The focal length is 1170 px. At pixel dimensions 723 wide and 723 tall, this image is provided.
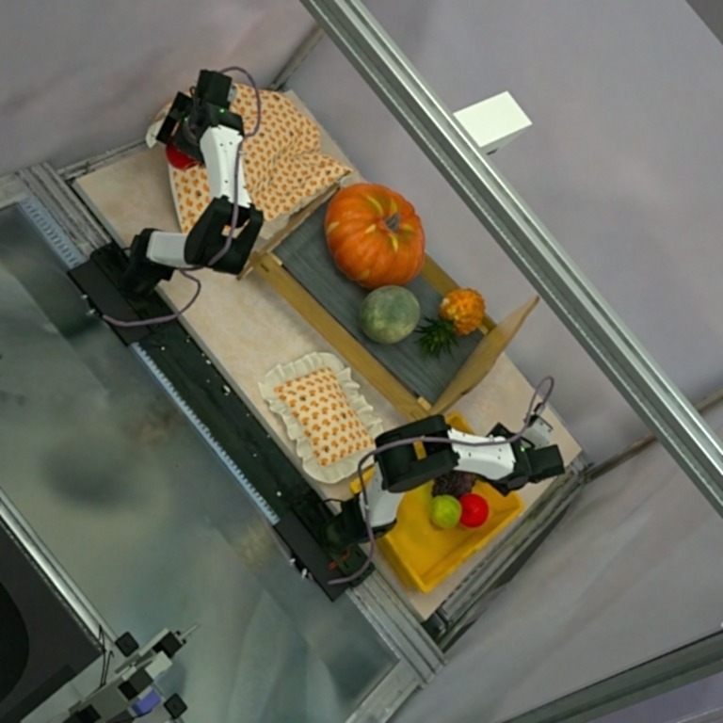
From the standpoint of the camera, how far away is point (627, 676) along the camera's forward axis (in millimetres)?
1509

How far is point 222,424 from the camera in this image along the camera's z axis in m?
2.217

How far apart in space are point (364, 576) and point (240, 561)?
256mm

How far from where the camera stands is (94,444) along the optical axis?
2.045m

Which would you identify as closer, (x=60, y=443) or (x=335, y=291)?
(x=60, y=443)

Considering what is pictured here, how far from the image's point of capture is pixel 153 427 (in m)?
2.129

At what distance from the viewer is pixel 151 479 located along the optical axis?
2073 mm

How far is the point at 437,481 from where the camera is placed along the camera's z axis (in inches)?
93.07

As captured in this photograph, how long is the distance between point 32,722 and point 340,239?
1.123m

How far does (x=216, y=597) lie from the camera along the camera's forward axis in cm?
203.2

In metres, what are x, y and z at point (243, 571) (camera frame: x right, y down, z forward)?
(-0.211, 0.376, 2.086)

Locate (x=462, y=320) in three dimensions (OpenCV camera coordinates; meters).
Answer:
(0.218, -0.088, 2.518)

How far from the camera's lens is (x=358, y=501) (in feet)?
6.965

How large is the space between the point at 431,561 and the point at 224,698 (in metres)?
0.562

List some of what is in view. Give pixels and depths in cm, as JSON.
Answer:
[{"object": "grey green melon", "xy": [393, 313], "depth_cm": 236.1}, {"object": "light green apple", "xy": [440, 509], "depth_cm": 235.0}, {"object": "orange pineapple", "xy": [465, 316], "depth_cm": 252.0}, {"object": "orange pumpkin", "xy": [363, 246], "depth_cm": 238.8}, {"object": "orange patterned pillow", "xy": [314, 415], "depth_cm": 230.0}]

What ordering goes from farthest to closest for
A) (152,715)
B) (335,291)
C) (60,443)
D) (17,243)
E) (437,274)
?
1. (437,274)
2. (335,291)
3. (17,243)
4. (60,443)
5. (152,715)

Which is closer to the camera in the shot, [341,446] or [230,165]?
[230,165]

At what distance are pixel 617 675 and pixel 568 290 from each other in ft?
1.865
